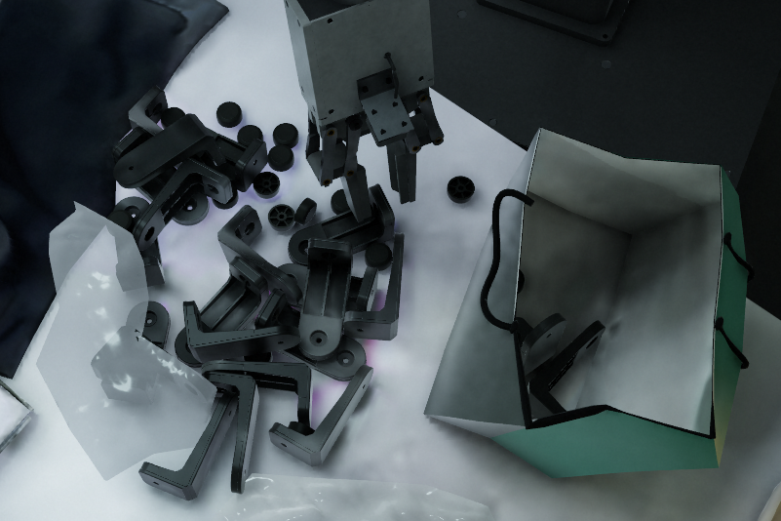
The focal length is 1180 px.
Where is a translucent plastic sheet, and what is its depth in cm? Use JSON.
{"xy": [117, 387], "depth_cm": 87.8}
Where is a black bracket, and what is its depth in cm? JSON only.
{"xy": [286, 334], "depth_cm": 89.5}
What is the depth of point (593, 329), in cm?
89.3
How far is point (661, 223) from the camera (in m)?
0.91
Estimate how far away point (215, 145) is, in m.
0.98
